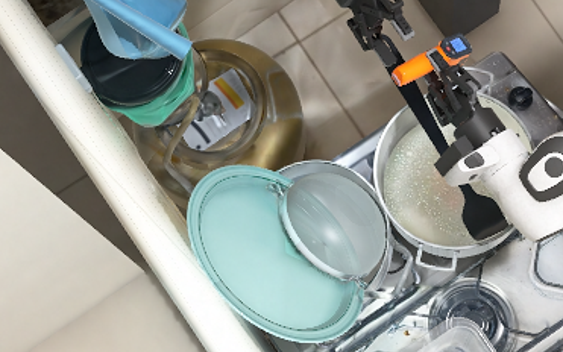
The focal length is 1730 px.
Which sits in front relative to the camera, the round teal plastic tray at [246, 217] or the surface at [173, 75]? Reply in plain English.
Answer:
The round teal plastic tray at [246, 217] is the nearer one.
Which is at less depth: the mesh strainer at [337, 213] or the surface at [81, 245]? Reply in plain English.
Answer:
The mesh strainer at [337, 213] is closer.
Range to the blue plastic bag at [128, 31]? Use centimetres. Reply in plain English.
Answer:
Depth: 289 cm.
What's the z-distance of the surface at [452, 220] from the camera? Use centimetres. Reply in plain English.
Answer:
It's roughly 307 cm from the lens.
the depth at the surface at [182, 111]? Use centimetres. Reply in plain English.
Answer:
Roughly 359 cm from the viewpoint.
